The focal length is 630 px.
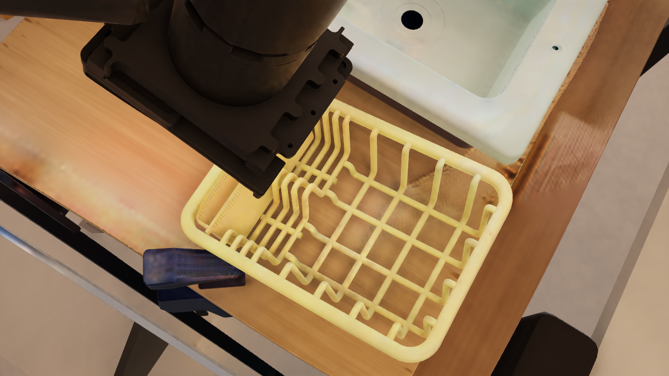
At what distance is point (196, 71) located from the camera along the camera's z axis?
0.252 metres

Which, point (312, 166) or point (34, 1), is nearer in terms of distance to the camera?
point (34, 1)

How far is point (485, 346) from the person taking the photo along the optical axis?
17.60 inches

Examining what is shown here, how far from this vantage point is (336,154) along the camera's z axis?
45.5 cm

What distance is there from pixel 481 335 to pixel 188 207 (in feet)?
0.733

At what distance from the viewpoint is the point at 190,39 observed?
0.235 metres

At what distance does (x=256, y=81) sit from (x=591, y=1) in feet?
0.959

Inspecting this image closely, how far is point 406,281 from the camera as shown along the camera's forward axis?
1.385 feet

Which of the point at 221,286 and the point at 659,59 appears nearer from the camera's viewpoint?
the point at 221,286

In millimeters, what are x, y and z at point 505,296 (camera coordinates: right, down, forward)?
(124, 79, 459)

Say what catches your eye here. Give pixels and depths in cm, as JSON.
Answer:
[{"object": "yellow dish rack", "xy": [232, 201], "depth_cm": 40.8}]

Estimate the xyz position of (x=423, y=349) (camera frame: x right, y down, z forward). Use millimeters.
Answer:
(50, 90, 353)

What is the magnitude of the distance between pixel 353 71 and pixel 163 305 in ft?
0.780

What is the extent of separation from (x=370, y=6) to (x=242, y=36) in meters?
0.283

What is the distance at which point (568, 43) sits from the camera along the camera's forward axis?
42.1 centimetres

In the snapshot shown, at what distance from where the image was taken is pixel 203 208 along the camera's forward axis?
407mm

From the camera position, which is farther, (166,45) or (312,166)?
(312,166)

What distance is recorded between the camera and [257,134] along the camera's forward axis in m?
0.274
